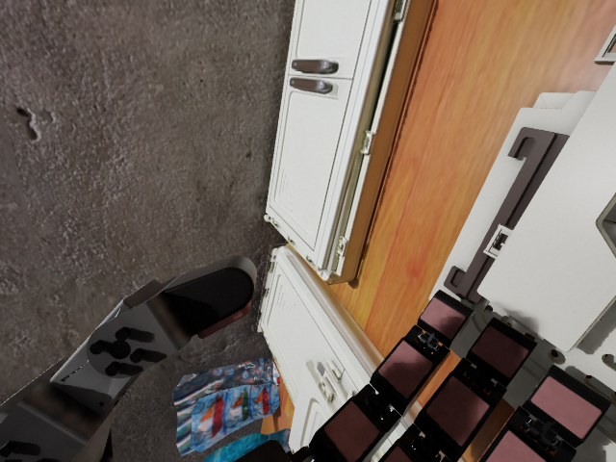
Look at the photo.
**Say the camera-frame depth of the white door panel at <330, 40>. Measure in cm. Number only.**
32.0

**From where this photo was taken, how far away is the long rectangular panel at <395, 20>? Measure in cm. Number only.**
25.9

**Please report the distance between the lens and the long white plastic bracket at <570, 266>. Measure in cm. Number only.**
15.5

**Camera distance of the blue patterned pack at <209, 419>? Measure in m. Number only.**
0.560

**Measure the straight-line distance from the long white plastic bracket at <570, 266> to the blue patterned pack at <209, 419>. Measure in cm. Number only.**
63.6

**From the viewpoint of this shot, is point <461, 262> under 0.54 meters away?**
Yes.

